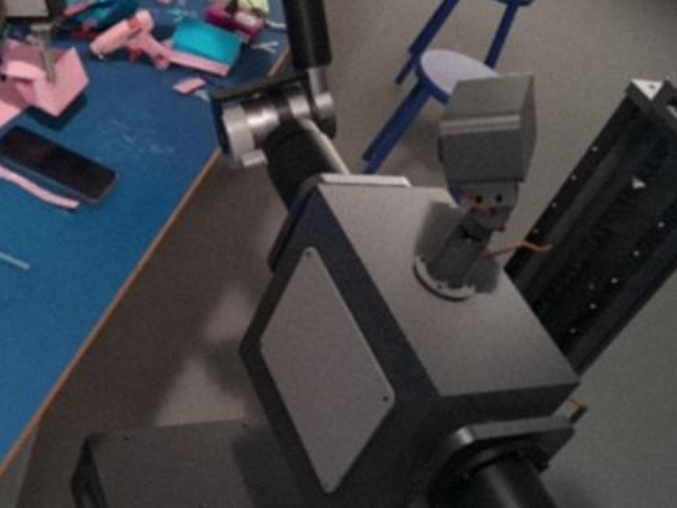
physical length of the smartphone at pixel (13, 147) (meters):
0.16
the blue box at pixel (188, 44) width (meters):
0.12
